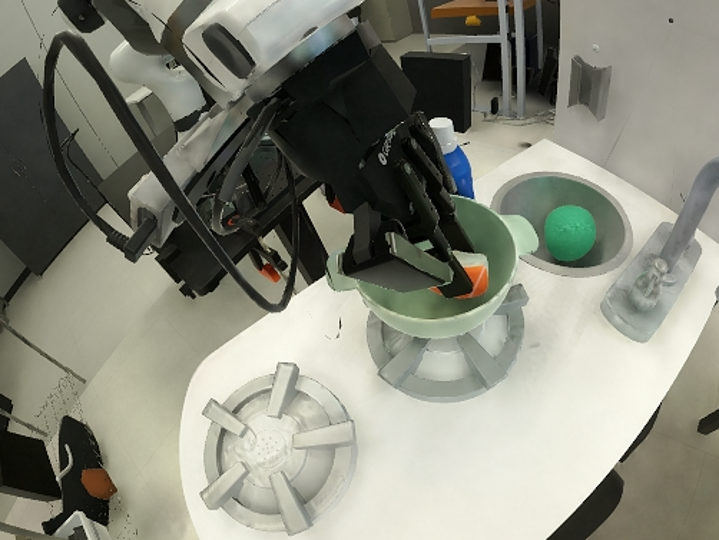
From the viewpoint of this photo, the tap knob seen at [640, 287] is 22 centimetres away.
Measured in 3D, the distance from the tap knob seen at [640, 287] to the spot at [454, 285] is 16 centimetres.
Between the spot at [354, 241] and the spot at [671, 466], the distance is 129 centimetres.
